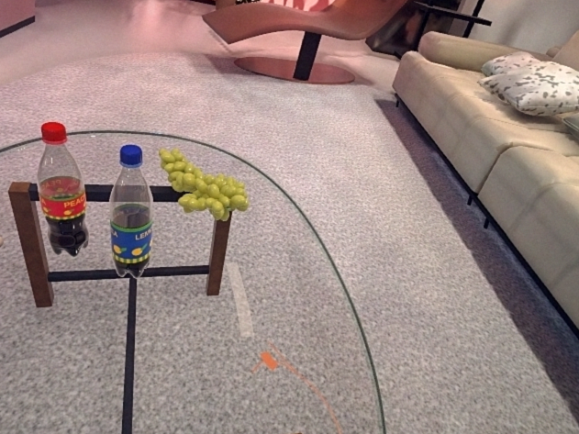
Any idea how far the spot at (537, 164) is from the clear bottle located at (56, 204)?
A. 309 cm
B. 604 cm
C. 158 cm
D. 1181 cm
C
Work out how far the clear bottle located at (56, 204) is from the camera's viewpoint.
A. 58 cm
B. 35 cm
A
Estimate the distance from the camera to the spot at (410, 304).
A. 129 cm
B. 59 cm
C. 27 cm
D. 12 cm
A
What distance is the spot at (488, 173) from the camera at?
A. 36 cm
B. 379 cm
C. 173 cm
D. 79 cm
C
what depth is the spot at (577, 255) at
A. 211 cm
B. 126 cm
B
Give the 3D distance separating the spot at (428, 257) and the spot at (488, 173).
A. 75 cm
B. 53 cm
B
